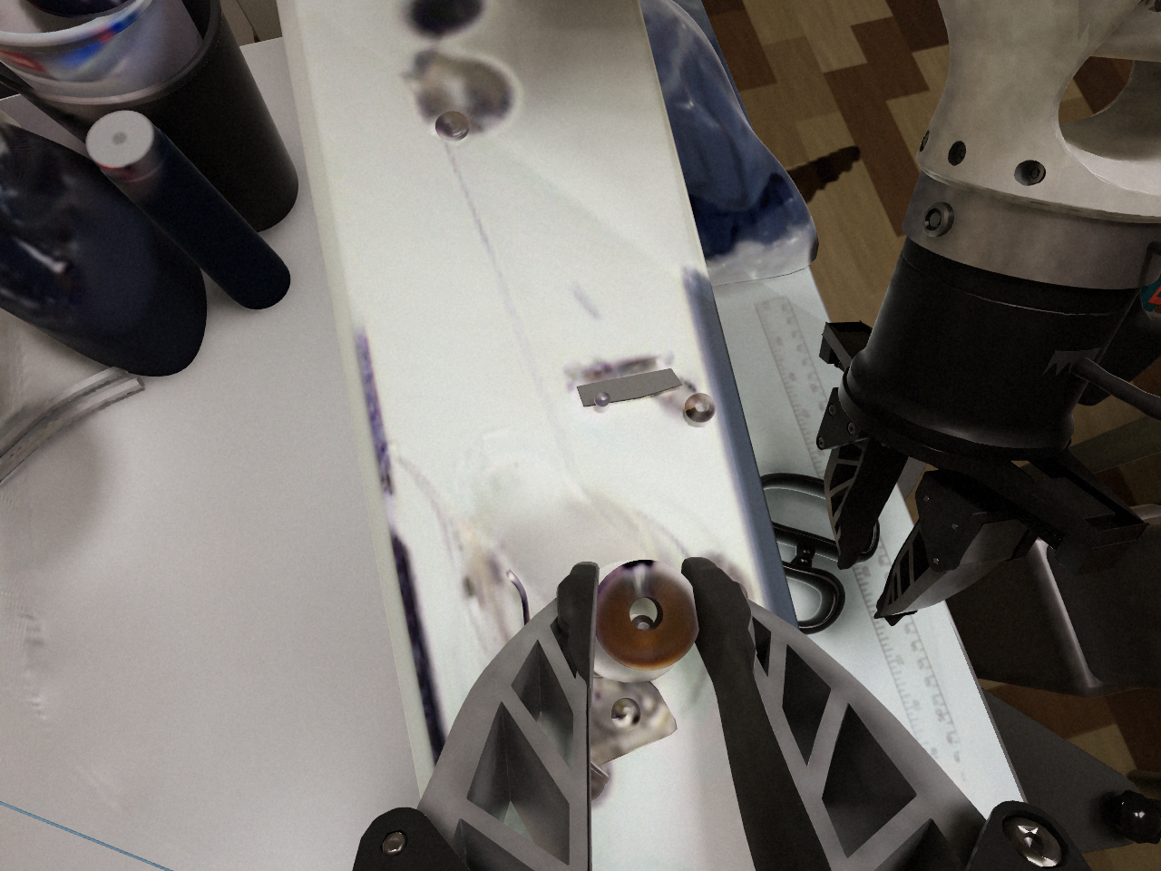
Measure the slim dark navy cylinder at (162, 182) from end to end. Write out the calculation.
Real size ≈ 13.2 cm
Opposite edges: (99, 119), (280, 300)
Size in the image = sqrt((280 - 99)^2 + (300 - 119)^2) = 256 px
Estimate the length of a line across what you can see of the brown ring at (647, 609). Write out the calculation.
Real size ≈ 2.1 cm
Opposite edges: (647, 560), (647, 670)
Size in the image = 670 - 560 = 110 px
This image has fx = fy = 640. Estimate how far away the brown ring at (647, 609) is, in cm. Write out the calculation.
Depth = focal length * real size / size in the image = 640 * 2.1 / 110 = 12.2 cm
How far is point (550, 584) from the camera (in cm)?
14.9
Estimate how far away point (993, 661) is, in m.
0.520
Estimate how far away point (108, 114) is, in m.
0.291
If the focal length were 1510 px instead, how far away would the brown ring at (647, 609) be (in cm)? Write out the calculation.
Depth = focal length * real size / size in the image = 1510 * 2.1 / 110 = 28.8 cm
